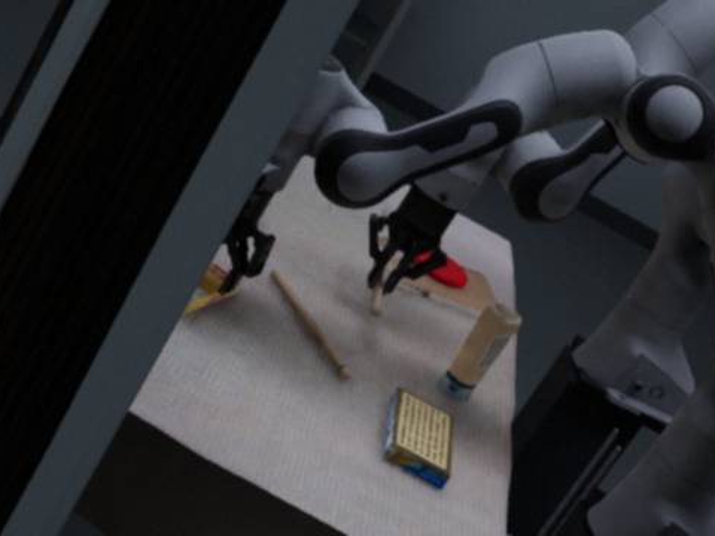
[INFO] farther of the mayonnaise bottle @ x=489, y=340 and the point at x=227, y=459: the mayonnaise bottle @ x=489, y=340
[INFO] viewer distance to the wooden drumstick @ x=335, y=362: 2.09 m
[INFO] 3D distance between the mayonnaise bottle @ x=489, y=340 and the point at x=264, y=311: 0.31 m
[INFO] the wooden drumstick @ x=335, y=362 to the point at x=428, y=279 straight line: 0.45 m
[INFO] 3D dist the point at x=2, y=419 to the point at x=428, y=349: 0.87 m
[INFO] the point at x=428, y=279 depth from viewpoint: 2.50 m
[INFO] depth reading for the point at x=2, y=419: 1.57 m
